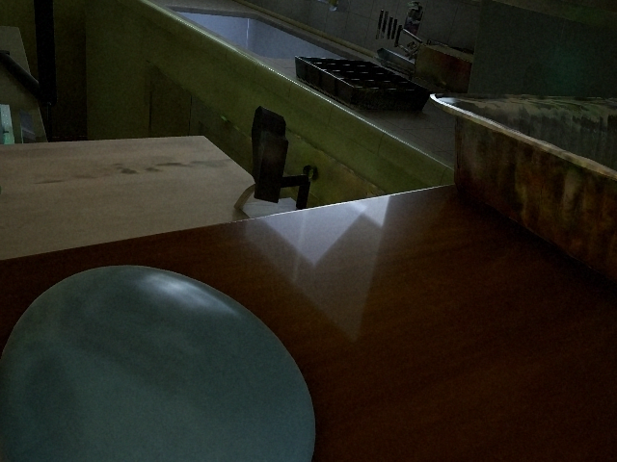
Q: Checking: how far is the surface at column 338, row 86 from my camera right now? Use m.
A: around 1.107 m
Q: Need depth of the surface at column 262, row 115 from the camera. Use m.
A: around 0.541 m
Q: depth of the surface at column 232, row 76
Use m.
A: around 1.430 m
